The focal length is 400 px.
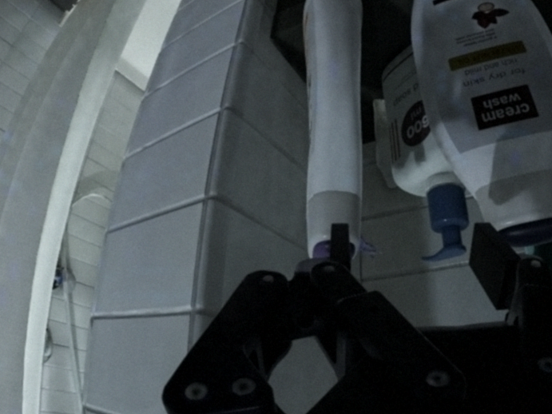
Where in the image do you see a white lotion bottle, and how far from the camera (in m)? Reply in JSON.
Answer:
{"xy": [335, 19], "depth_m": 0.245}

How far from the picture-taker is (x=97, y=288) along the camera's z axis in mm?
306

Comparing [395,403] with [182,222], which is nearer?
[395,403]

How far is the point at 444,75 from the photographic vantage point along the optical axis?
234 mm

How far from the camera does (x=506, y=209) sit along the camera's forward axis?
0.592 ft

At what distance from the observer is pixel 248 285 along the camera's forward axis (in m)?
0.114

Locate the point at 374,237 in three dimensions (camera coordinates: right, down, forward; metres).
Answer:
(0.112, 0.035, 0.439)

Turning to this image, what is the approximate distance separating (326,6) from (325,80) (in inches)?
2.96

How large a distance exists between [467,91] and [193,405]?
23.0cm

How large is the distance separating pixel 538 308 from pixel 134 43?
5.613ft

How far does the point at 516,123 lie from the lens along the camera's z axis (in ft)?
0.629

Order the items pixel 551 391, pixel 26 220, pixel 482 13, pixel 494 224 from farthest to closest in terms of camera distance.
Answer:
1. pixel 26 220
2. pixel 482 13
3. pixel 494 224
4. pixel 551 391

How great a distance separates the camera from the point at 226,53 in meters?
0.324

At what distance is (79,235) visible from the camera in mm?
1270

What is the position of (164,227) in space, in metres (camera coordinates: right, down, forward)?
(-0.080, 0.014, 0.274)

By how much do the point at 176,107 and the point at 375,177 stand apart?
0.255 meters

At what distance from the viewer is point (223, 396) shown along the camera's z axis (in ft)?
0.242
